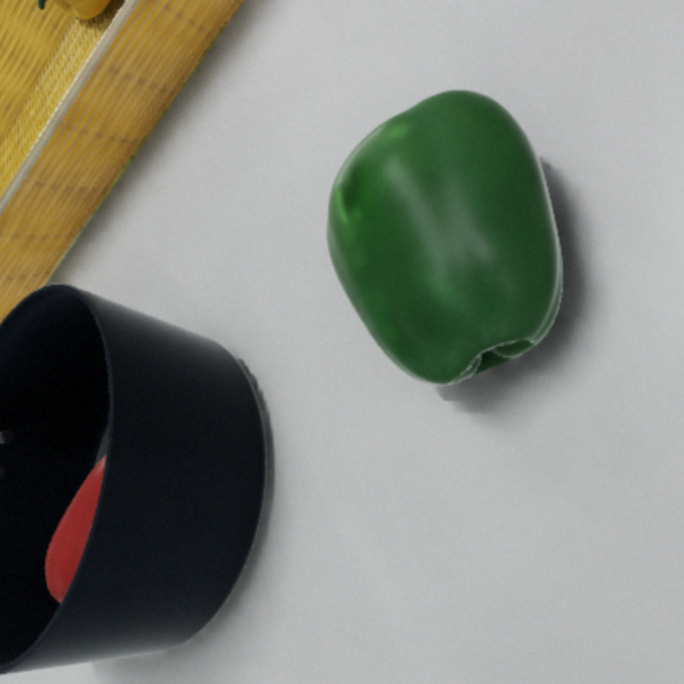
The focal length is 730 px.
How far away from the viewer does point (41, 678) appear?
43.0 cm

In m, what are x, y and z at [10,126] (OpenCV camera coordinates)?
(-0.309, -0.201, 0.685)

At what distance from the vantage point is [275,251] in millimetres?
371

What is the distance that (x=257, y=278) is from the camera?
37.6 centimetres

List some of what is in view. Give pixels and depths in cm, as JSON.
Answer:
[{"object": "green bell pepper", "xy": [426, 278], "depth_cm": 22.9}, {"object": "black saucepan", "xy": [167, 416], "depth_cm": 29.3}]

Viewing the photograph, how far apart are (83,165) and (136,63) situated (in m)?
0.08

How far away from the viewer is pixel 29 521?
402 millimetres

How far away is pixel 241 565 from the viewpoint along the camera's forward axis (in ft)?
1.05

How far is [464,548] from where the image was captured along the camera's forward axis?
0.26m

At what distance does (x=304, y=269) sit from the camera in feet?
1.16

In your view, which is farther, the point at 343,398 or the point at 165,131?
the point at 165,131

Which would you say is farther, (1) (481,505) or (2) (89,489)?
(2) (89,489)

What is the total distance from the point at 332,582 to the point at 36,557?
7.49 inches

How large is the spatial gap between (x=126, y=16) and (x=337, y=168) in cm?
15.8

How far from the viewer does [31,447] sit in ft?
1.34

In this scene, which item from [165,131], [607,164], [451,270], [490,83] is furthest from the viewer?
[165,131]

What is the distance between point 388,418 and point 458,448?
0.120 feet

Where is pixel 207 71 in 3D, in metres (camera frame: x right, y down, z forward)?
(-0.085, -0.171, 0.464)
